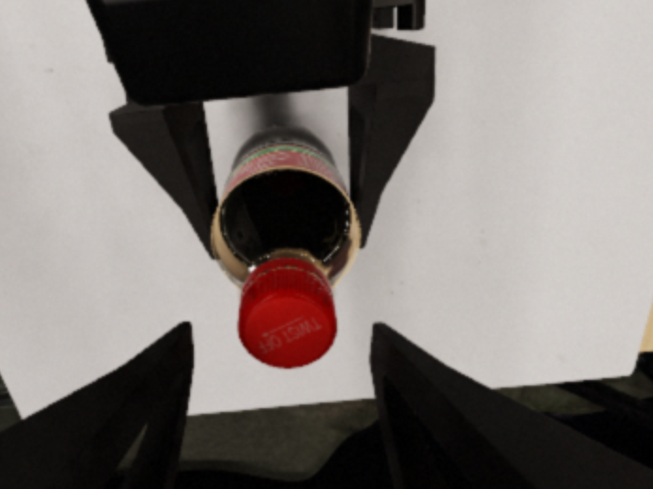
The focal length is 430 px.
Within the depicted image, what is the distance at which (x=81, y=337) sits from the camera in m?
0.313

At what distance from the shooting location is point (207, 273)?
0.299 meters

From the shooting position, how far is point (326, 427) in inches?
53.26

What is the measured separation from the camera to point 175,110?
146 mm

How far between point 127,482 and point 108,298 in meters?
0.237

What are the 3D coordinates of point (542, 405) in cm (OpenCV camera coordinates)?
(59.4, 44.7, 138.6)

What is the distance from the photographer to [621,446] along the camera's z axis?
1.230 metres

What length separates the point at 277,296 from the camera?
12.1cm

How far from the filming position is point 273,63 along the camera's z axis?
0.065 meters

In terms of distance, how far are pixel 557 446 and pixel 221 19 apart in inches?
2.99

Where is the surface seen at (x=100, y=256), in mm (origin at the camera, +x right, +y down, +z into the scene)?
(-162, 6, 283)

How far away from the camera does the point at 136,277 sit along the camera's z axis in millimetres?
294
